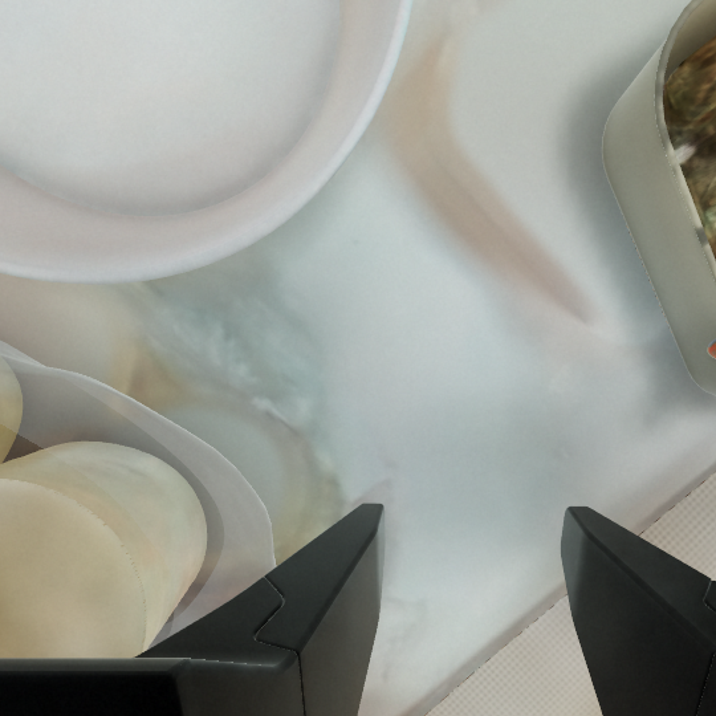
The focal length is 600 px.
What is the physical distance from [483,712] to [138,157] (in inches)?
8.40

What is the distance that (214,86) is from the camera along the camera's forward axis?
18.1cm

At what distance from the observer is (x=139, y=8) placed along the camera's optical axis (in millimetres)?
181

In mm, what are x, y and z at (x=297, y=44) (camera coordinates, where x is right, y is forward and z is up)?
(-11, 179, 77)

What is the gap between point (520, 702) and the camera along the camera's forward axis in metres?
0.202

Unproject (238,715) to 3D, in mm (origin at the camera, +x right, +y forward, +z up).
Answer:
(-9, 45, -28)

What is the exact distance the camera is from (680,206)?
0.158 m

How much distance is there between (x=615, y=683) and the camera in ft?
0.244

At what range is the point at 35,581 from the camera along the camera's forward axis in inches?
6.29

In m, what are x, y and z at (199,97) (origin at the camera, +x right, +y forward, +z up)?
(-0.036, 0.181, 0.063)

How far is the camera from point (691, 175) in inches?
8.15

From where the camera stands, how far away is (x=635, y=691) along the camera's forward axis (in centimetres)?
6.8

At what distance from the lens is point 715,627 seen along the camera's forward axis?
0.056 m
